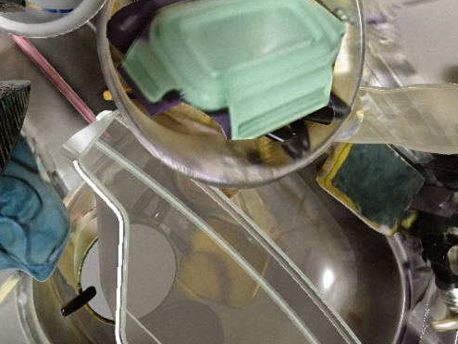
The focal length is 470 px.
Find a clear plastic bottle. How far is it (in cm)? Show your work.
Position in the image: (376, 118)
Endpoints: (415, 150), (422, 83)
Span in the image = √((422 - 415)² + (150 - 83)²) = 67 px
Actual span ≈ 5.5 cm
Depth = focal length · actual span / span in the image = 470 · 5.5 / 67 = 38.6 cm
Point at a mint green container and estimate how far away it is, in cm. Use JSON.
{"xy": [267, 36], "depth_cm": 37.6}
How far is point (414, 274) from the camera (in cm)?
58.0
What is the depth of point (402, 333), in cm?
57.6
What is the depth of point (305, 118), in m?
0.407
